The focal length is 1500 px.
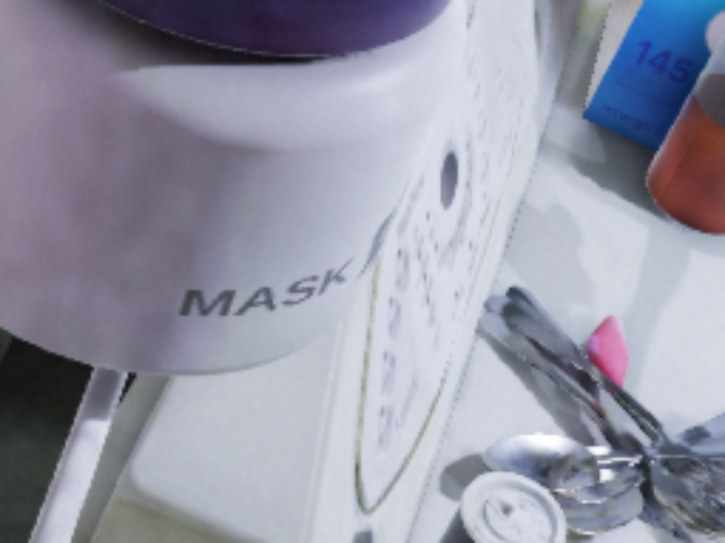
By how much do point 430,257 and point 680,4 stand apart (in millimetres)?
310

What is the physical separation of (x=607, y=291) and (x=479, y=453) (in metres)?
0.165

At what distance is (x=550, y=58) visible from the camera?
0.961 metres

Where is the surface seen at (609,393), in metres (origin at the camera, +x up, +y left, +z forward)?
(-0.062, -0.126, 0.760)

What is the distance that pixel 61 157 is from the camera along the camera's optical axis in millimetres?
245

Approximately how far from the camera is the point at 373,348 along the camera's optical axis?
1.996 feet

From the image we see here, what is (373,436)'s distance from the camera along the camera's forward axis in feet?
2.003

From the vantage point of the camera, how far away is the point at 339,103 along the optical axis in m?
0.245

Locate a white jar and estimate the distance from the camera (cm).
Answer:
(89, 248), 25.5 cm

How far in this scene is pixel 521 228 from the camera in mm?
861

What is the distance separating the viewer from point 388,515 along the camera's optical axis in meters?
0.642

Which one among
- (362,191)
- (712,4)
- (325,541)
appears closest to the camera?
(362,191)

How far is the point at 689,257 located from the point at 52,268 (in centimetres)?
68.0

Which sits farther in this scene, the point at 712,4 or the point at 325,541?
the point at 712,4

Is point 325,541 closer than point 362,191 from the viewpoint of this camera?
No

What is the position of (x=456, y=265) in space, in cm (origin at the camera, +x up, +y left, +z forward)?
(0.3, -4.6, 73.4)

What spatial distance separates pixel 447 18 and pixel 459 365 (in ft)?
1.632

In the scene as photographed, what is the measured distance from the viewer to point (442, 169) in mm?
705
